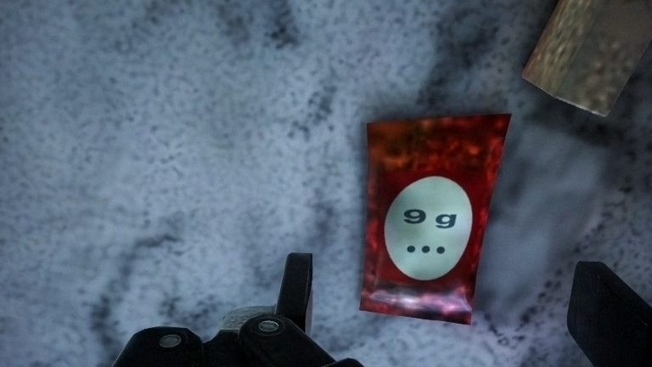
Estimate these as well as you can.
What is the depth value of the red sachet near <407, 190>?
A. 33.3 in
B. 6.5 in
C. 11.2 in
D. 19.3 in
B. 6.5 in
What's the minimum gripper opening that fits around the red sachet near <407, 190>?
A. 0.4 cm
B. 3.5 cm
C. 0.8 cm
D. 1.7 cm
B. 3.5 cm
